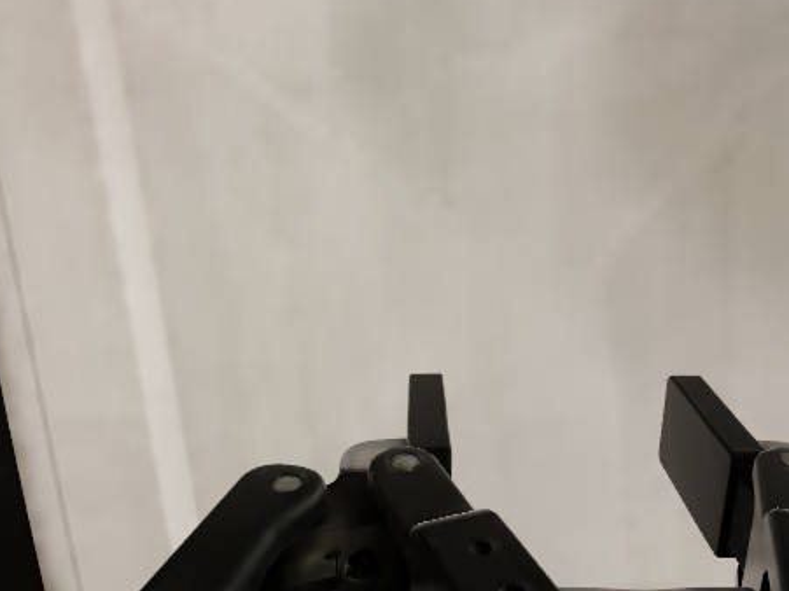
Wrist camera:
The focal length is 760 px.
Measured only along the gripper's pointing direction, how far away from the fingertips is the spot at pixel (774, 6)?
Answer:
136 mm
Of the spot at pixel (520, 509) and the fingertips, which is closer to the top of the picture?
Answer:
the fingertips
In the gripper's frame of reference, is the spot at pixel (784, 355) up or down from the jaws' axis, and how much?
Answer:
down: 34 mm
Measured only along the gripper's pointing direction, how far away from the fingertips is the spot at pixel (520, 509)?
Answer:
111 mm
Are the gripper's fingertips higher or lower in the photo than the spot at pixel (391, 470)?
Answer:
higher
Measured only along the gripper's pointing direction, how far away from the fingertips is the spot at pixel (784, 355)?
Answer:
117 mm
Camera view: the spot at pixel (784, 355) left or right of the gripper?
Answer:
right
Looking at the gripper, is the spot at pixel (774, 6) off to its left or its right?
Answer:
right
